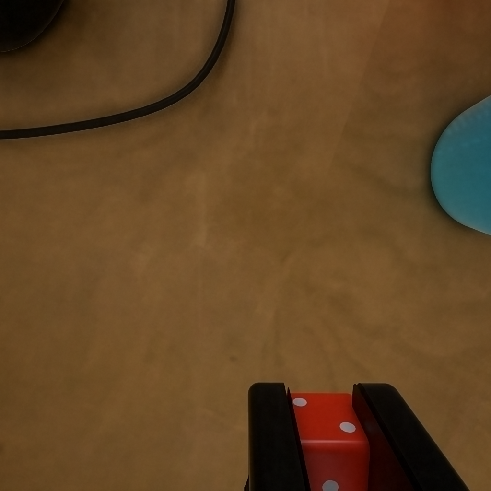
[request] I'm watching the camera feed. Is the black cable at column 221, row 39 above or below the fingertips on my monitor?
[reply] above
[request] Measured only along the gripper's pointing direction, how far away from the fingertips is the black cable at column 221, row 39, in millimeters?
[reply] about 98 mm
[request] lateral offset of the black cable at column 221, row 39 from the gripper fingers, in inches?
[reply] 0.9 in left
